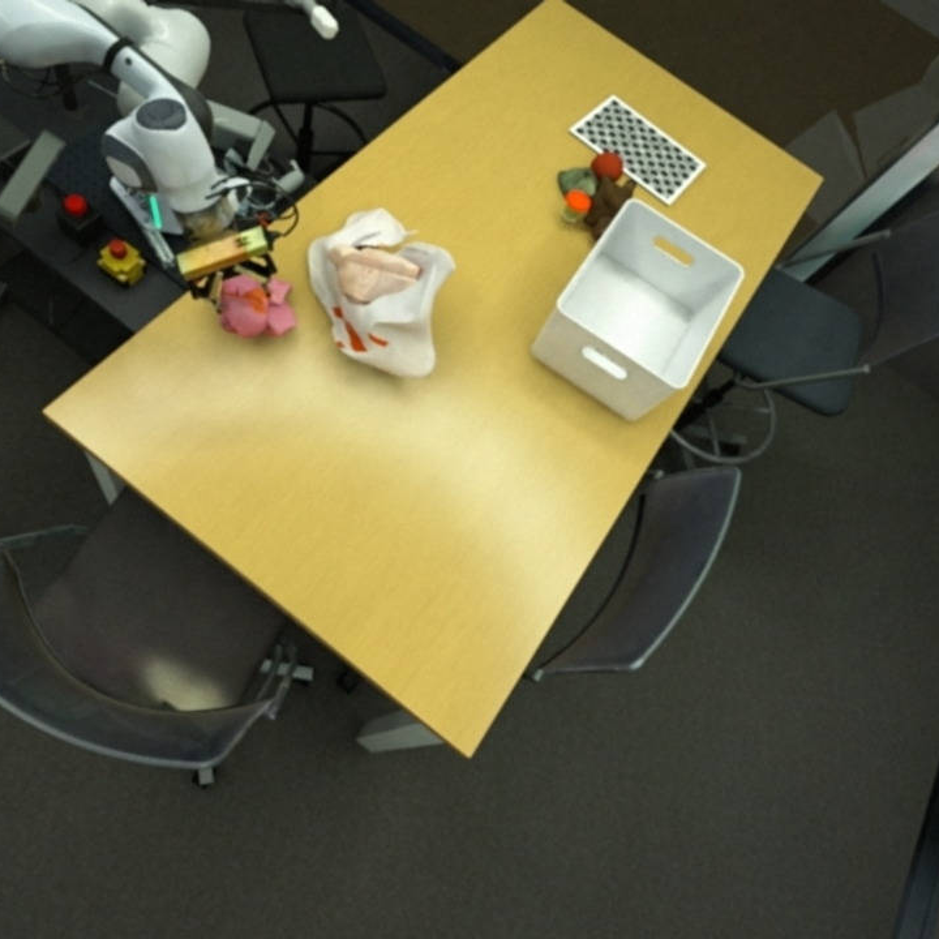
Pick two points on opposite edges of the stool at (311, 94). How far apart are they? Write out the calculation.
True size: about 35.9 cm
Edges: (270, 96), (385, 93)
Size in pixels = sqrt((385 - 270)^2 + (96 - 93)^2) = 115 px
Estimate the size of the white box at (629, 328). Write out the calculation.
True size: about 41.1 cm
Edges: (588, 393), (691, 234)
Size in pixels = sqrt((691 - 588)^2 + (393 - 234)^2) = 189 px
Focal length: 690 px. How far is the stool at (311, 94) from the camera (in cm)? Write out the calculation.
Distance = focal length * true size / size in pixels = 690 * 35.9 / 115 = 215.4 cm
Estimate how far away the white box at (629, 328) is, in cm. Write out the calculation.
Distance = focal length * true size / size in pixels = 690 * 41.1 / 189 = 150.0 cm
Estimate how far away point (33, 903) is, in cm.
171.7
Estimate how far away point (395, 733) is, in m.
1.55
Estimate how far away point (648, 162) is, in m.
1.75
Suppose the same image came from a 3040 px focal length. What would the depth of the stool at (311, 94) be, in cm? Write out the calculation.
Distance = focal length * true size / size in pixels = 3040 * 35.9 / 115 = 949.0 cm
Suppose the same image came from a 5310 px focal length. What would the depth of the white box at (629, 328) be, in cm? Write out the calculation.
Distance = focal length * true size / size in pixels = 5310 * 41.1 / 189 = 1154.7 cm
